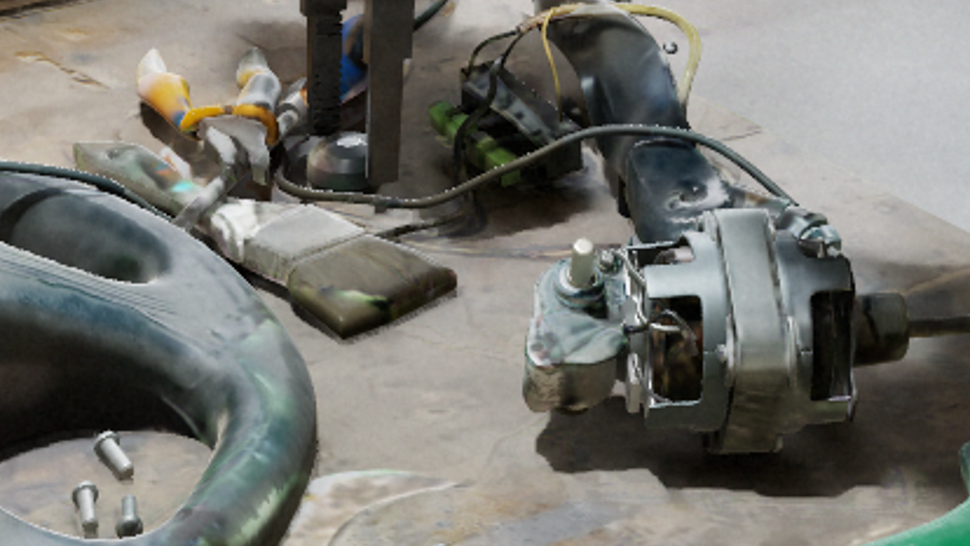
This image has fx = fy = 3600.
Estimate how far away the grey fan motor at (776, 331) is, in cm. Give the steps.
Real size ≈ 8.0 cm
Edge pixels: (748, 451), (798, 239)
Apparent size = sqrt((798 - 748)^2 + (451 - 239)^2) = 218 px
Distance = focal length * real size / apparent size = 3600 * 8.0 / 218 = 132.1 cm
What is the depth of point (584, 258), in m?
1.28
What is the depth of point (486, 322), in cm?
140.5
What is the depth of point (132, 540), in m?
1.18
